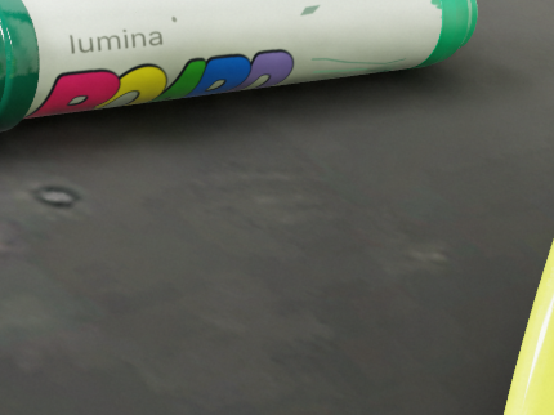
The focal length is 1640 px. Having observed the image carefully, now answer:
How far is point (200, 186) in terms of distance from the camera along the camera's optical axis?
0.657 ft

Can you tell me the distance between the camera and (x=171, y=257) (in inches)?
7.25

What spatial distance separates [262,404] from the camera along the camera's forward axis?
165 millimetres

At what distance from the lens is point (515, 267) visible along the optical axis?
206mm

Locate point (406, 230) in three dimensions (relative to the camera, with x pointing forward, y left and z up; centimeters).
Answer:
(20.6, -1.6, -0.3)

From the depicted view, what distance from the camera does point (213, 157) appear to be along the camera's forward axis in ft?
0.682

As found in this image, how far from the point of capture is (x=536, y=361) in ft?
0.473

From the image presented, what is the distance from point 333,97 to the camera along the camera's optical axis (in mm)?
235

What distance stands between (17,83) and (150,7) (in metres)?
0.024

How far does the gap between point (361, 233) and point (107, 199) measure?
0.106 ft

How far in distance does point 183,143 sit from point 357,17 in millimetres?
35

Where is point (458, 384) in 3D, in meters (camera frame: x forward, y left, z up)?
(0.178, -0.019, -0.019)

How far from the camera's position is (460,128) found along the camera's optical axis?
0.782 ft
